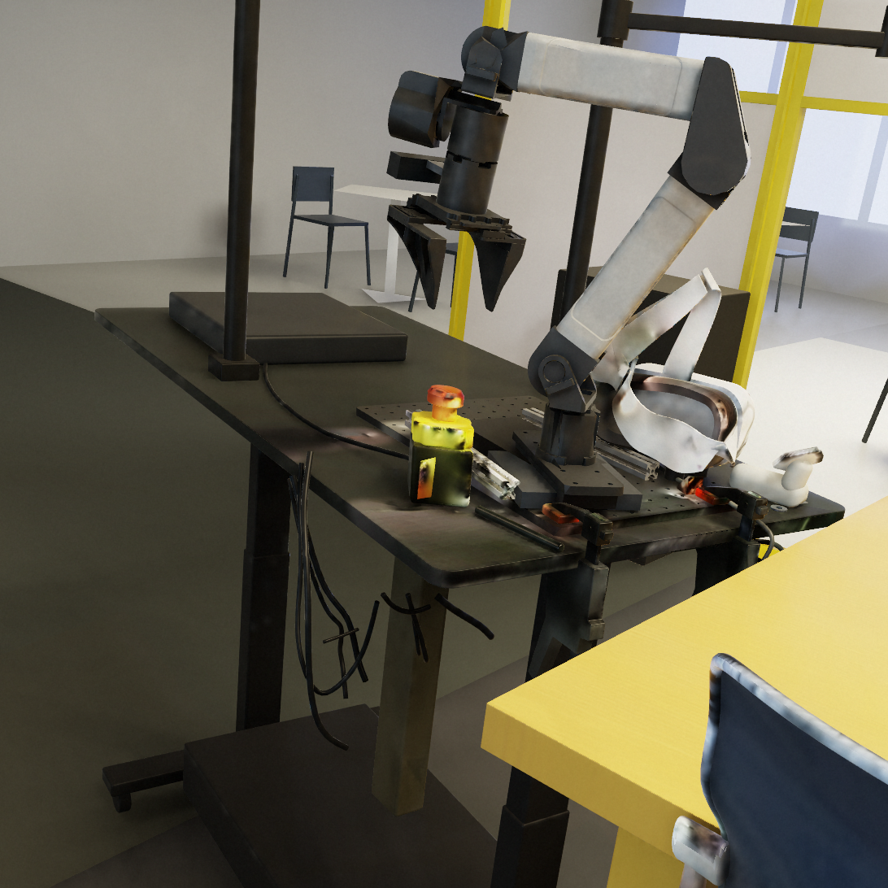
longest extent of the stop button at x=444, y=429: 0.4 ft
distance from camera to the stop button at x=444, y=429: 3.8 ft
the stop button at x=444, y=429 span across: 0.2 ft
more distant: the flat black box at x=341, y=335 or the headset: The flat black box
